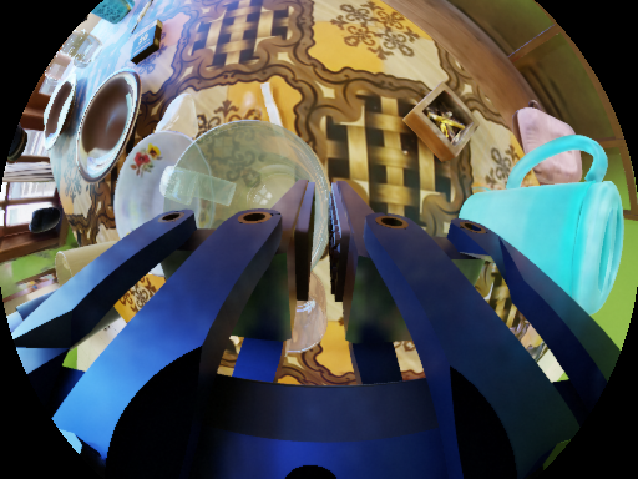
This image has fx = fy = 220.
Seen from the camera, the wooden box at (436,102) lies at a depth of 23 cm.
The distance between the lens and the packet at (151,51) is 22 cm.
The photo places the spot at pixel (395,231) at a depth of 3 cm.
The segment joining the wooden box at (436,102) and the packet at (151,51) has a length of 50 cm.
